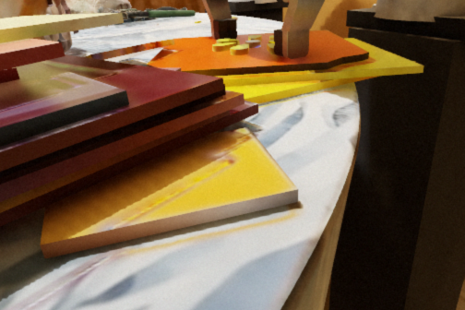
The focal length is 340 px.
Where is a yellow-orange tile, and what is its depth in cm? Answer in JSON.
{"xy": [121, 208], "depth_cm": 9.4}
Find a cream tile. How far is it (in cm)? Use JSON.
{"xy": [82, 21], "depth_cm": 13.9}
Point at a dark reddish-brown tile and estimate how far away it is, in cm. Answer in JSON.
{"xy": [15, 214], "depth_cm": 9.1}
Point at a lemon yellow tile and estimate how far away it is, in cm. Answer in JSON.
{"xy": [379, 65], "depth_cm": 20.9}
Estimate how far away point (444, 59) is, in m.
0.335
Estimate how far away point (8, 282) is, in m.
0.078
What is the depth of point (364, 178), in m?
0.471
